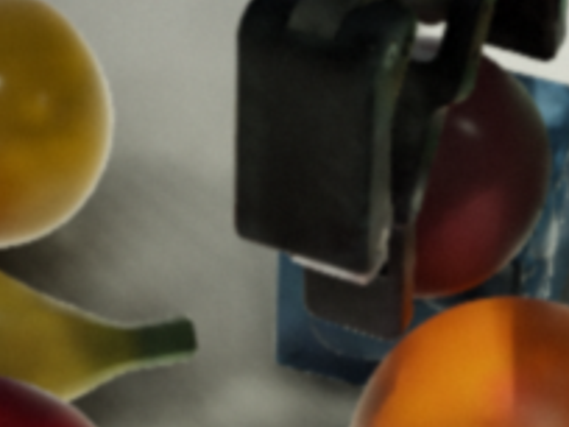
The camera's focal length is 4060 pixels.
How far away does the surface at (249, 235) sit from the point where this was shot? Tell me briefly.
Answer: Depth: 0.756 m.
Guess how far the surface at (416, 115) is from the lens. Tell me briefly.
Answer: Somewhere near 0.762 m.
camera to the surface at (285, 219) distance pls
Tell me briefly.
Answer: I'd say 0.749 m.
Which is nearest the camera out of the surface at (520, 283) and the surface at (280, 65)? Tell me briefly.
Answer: Pretty sure it's the surface at (280, 65).
